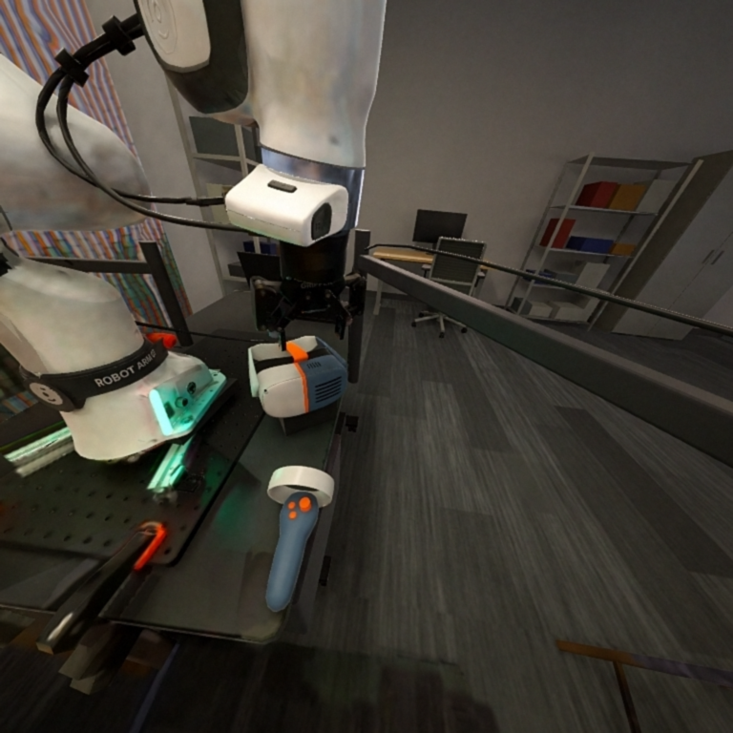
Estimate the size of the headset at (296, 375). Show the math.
Physical span ~ 16.8 cm
Endpoints: (251, 384), (347, 367)
Apparent span = sqrt((347 - 251)**2 + (384 - 367)**2) = 97 px
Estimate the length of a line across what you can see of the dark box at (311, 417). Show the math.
Physical span ~ 11.2 cm
Endpoints: (282, 426), (336, 410)
Apparent span = sqrt((336 - 282)**2 + (426 - 410)**2) = 56 px
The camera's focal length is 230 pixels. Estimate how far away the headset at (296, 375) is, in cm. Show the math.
Distance from the camera = focal length * physical span / apparent span = 230 * 16.8 / 97 = 39.8 cm
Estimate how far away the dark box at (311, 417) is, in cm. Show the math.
Distance from the camera = focal length * physical span / apparent span = 230 * 11.2 / 56 = 46.0 cm
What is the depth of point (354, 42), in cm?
13.9
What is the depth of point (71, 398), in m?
0.276
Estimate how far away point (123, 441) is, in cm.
32.9
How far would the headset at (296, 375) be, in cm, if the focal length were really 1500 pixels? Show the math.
Distance from the camera = focal length * physical span / apparent span = 1500 * 16.8 / 97 = 259.8 cm
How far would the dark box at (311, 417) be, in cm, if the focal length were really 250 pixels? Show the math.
Distance from the camera = focal length * physical span / apparent span = 250 * 11.2 / 56 = 50.0 cm
